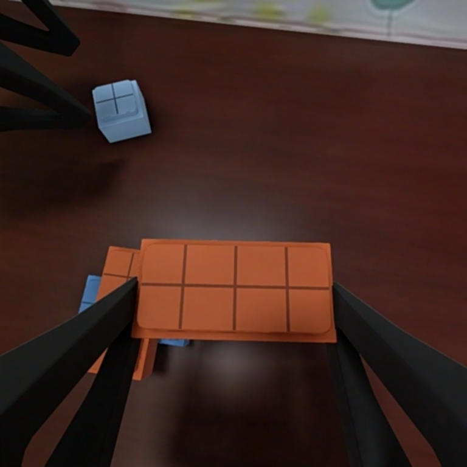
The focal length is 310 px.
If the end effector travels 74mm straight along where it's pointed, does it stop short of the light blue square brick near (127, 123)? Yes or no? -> Yes
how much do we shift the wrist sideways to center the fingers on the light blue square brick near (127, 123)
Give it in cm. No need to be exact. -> It's 8cm left.
